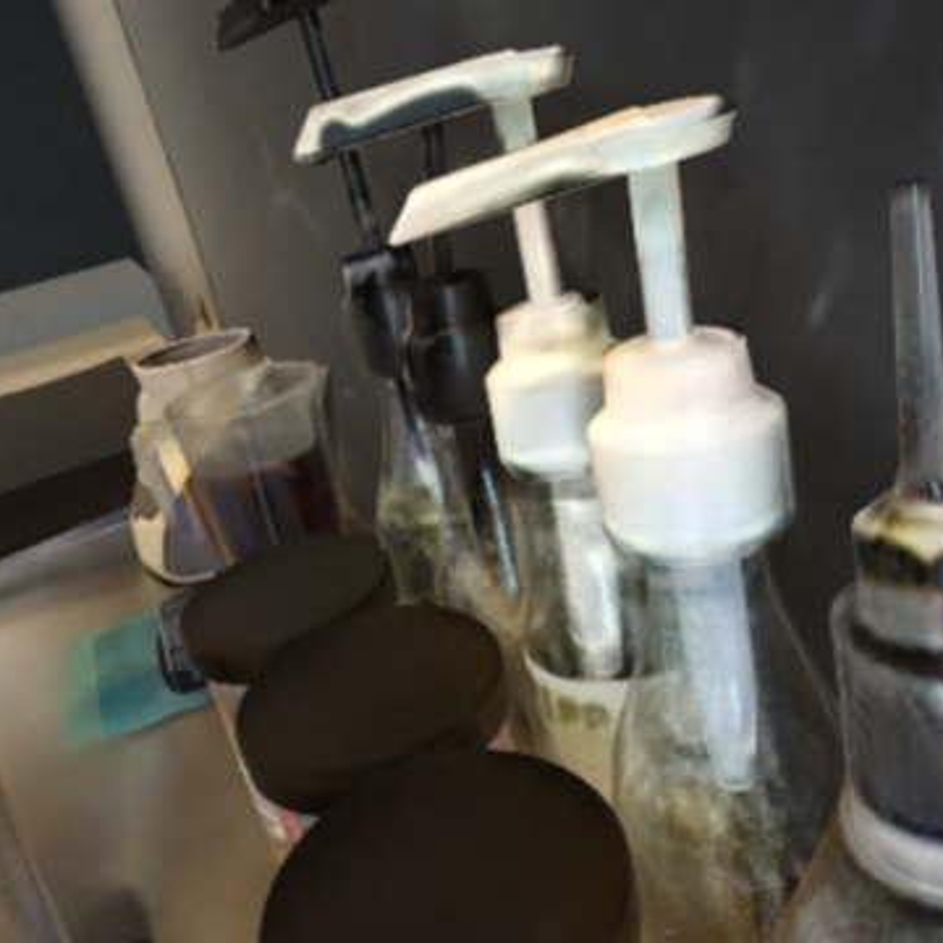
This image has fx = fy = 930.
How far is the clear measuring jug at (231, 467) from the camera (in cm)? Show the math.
True size ≈ 15.4 cm
Edge pixels: (149, 490), (337, 439)
Size in the image = √((337 − 149)² + (490 − 439)²) = 195 px
Distance from the camera = focal length × true size ÷ size in the image = 930 × 15.4 ÷ 195 = 73.4 cm
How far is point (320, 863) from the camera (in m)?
0.240
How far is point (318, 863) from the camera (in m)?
0.241
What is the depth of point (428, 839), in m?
0.239
